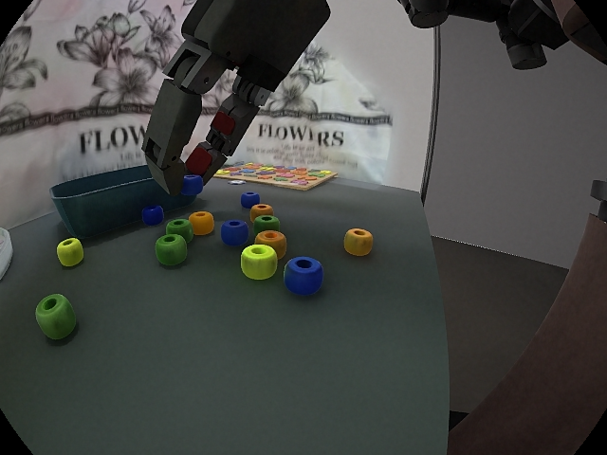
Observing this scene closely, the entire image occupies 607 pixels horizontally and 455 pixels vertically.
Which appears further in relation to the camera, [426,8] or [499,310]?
[499,310]

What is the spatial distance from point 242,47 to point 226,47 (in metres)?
0.019

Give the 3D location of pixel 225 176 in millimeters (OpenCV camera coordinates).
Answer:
(-184, -119, 544)

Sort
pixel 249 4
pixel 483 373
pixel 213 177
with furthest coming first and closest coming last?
pixel 483 373
pixel 213 177
pixel 249 4

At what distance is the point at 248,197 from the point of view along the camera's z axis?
0.334 metres

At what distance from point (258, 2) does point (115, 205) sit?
0.250m

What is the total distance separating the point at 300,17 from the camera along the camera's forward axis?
176 mm

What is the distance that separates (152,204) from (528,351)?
1.535ft

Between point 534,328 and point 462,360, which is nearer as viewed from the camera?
point 462,360

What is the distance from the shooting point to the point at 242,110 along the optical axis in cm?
25.0

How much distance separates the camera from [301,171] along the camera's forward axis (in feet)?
2.111

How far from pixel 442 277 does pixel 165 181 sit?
186.2cm

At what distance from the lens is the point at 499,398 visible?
0.511 ft

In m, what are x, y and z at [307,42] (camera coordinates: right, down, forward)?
(0.005, -0.213, 0.223)

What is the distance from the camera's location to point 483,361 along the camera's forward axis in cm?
83.2

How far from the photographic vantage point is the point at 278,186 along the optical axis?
19.26 inches

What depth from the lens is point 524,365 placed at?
5.57 inches

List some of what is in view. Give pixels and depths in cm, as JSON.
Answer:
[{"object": "green bead", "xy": [58, 325], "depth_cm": 8.1}, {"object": "number puzzle", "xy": [304, 182], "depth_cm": 49.6}, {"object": "yellow-green bead", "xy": [263, 263], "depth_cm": 17.2}, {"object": "blue bead", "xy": [196, 183], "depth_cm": 24.7}]
